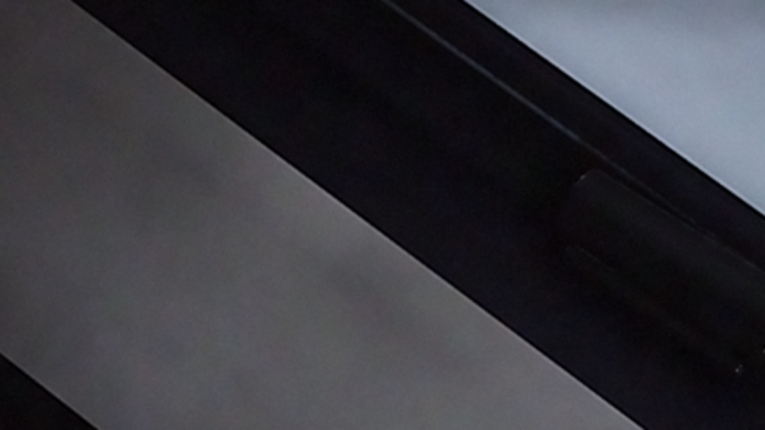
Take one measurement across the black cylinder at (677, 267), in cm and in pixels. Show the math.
Actual size ≈ 1.5 cm
Endpoints: (646, 318), (699, 232)
Size in pixels = √((699 − 646)² + (318 − 232)²) = 101 px
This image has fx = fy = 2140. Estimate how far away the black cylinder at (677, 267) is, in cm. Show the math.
Distance from the camera = focal length × actual size / size in pixels = 2140 × 1.5 / 101 = 31.8 cm
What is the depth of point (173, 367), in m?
1.017
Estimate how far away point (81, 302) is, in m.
1.027
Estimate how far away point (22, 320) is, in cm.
101.8
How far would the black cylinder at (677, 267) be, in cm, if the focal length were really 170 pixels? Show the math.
Distance from the camera = focal length × actual size / size in pixels = 170 × 1.5 / 101 = 2.5 cm
